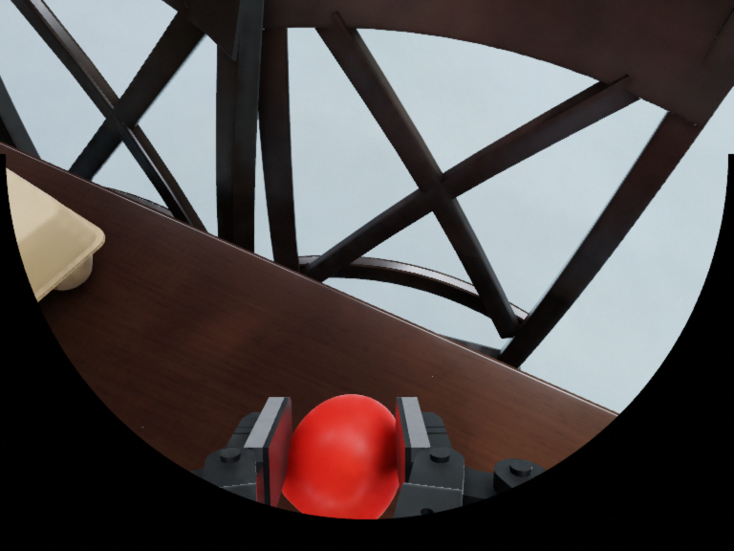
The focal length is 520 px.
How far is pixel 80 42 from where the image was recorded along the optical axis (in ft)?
5.411

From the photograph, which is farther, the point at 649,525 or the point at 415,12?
the point at 415,12

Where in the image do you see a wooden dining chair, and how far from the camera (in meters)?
(678, 37), 0.394 meters

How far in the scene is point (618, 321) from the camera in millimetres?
1262

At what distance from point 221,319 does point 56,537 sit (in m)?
0.357

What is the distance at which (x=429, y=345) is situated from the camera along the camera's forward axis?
0.362 metres

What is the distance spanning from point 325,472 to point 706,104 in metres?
0.417

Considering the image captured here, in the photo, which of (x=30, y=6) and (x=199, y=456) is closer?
(x=199, y=456)

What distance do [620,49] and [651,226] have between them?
1.166m

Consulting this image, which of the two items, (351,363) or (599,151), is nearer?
(351,363)

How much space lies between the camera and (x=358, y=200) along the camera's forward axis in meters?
1.399

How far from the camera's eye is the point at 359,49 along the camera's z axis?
18.03 inches

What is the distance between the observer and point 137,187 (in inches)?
53.79

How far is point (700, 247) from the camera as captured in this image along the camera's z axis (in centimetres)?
140.3

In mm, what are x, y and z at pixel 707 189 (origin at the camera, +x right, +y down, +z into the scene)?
(990, -248, 1518)

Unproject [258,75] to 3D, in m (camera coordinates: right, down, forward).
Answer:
(-0.091, -0.168, 0.440)

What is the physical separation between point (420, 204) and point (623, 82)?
0.227 m

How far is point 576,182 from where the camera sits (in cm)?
149.5
